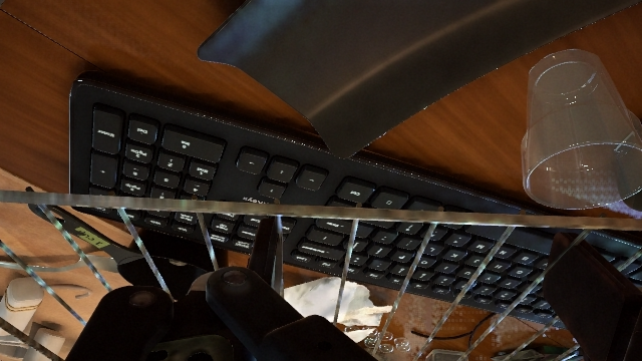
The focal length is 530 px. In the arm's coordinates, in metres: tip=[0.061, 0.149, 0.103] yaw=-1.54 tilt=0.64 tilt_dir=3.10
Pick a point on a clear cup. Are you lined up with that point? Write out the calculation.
Clear cup: pixel (570, 86)
Spot straight below the gripper: (407, 8)
Offset right in the picture ≈ 0.074 m
Offset up in the picture ≈ -0.014 m
Picture right, in the arm's axes = (cos(yaw), sin(yaw)) = (cos(-1.54), sin(-1.54)) = (0.031, -1.000)
Picture up, in the arm's axes = (-sin(yaw), cos(yaw)) = (1.000, 0.031)
Move = offset right × picture right + offset up × picture up = 0.074 × (0.031, -1.000) + (-0.014) × (1.000, 0.031) = (-0.012, -0.074) m
Goal = tip + move = (0.061, 0.149) + (-0.012, -0.074) = (0.049, 0.075) m
Distance to move = √((-0.012)² + (-0.074)²) = 0.075 m
Lined up (within 0.02 m)? 0.075 ≥ 0.02, so no
